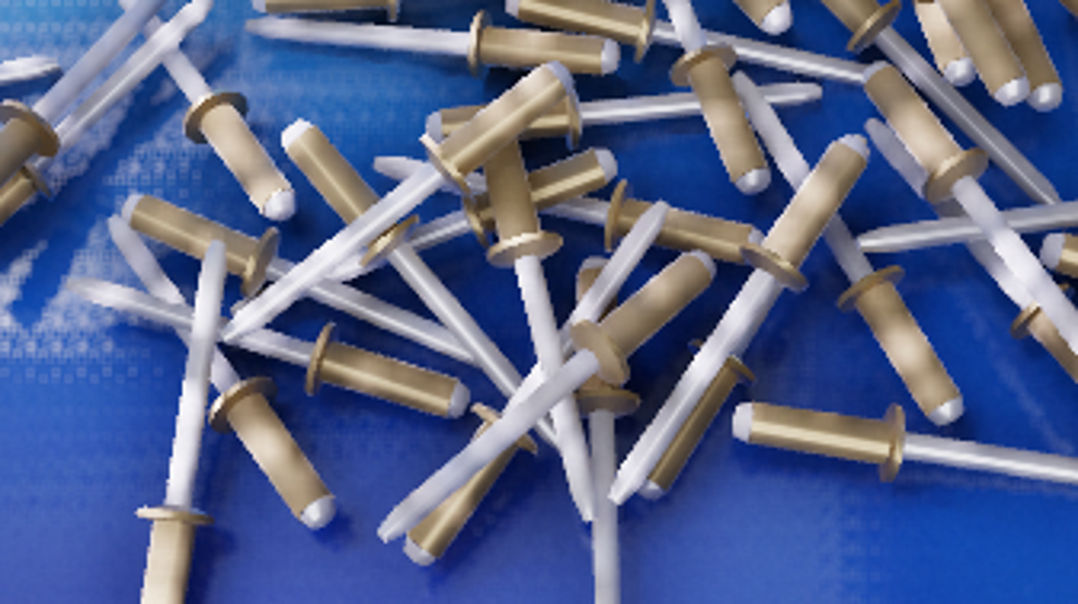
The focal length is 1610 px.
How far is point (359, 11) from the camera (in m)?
0.181
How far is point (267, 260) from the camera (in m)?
0.161
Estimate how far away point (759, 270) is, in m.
0.153
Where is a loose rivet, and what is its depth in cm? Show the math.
Pixel: (519, 7)
Endpoints: (515, 18), (674, 31)
Size in pixels = sqrt((674 - 515)^2 + (31 - 18)^2) = 160 px
Actual size: about 1.7 cm
Depth = focal length * actual size / size in pixels = 1610 * 1.7 / 160 = 17.1 cm
